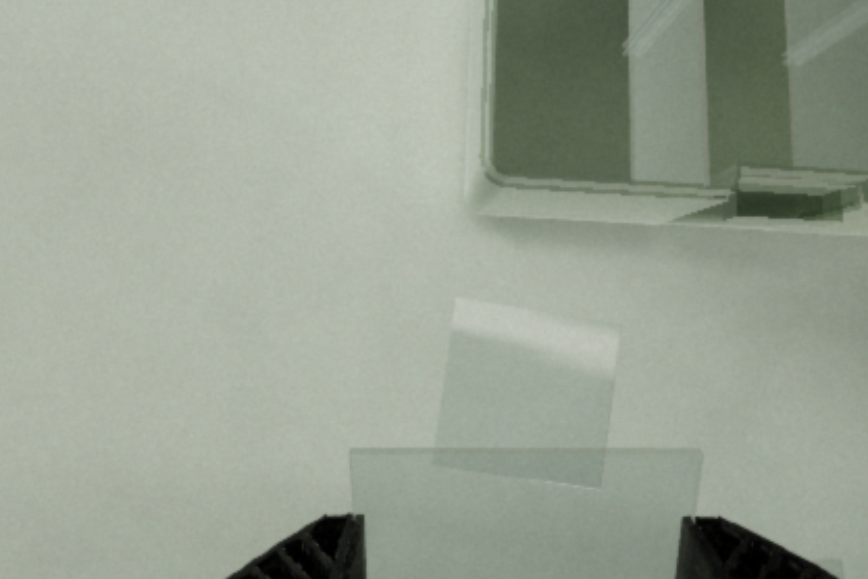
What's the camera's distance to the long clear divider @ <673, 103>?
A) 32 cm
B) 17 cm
B) 17 cm
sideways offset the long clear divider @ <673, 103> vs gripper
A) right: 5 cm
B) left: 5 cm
A) right: 5 cm
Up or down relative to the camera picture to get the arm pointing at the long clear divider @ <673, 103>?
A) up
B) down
A) up
